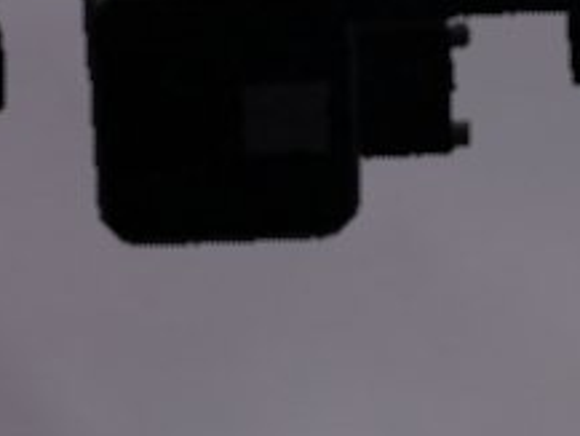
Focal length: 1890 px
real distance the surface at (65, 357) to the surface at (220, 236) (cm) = 2
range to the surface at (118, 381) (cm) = 16
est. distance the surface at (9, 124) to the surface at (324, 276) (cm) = 3
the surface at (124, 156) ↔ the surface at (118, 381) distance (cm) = 3
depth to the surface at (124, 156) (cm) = 14
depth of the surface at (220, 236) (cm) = 15
